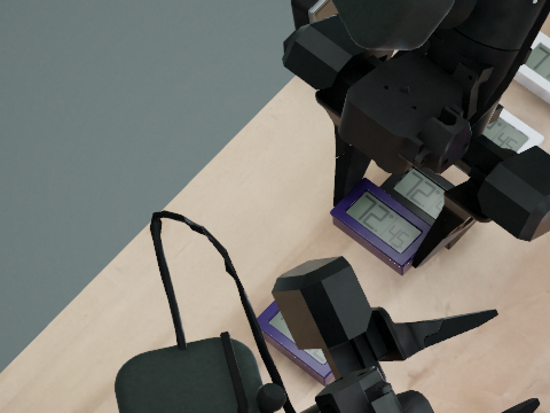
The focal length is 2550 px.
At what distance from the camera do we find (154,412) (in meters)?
1.21

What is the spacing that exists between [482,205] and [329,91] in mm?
120

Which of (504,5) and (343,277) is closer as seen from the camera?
(343,277)

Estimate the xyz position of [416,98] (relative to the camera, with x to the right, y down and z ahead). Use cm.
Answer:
(7.8, -6.0, 141.0)

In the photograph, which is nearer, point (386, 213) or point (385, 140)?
point (385, 140)

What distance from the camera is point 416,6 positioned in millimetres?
1339

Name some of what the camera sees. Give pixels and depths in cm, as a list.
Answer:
- dark purple box (369, 212): 151.5 cm

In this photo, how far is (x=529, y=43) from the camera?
4.502ft

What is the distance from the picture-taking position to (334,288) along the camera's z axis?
1283 millimetres

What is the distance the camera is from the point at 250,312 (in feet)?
4.07

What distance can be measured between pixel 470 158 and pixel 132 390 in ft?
1.07

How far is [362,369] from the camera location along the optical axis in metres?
1.26

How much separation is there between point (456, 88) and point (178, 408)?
305mm

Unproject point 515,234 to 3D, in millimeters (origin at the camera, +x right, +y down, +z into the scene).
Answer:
(134, 16, 1426)

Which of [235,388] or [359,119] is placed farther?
[359,119]

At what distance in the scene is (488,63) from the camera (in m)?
1.42

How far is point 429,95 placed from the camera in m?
1.41

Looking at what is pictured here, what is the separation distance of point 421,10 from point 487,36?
8.0cm
